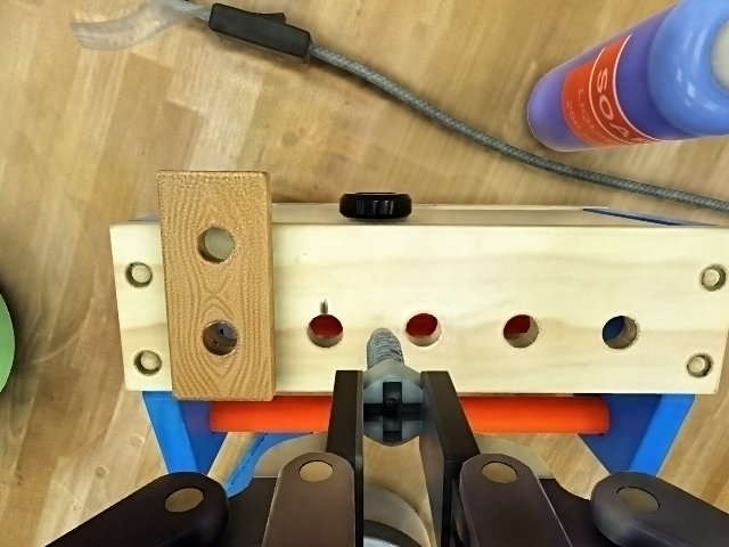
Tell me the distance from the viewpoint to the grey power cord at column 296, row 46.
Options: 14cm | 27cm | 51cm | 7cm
27cm

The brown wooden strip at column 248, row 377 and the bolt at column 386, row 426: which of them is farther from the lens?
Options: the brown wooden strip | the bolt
the brown wooden strip

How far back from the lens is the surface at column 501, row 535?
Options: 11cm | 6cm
6cm

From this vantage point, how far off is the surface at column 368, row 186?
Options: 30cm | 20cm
30cm

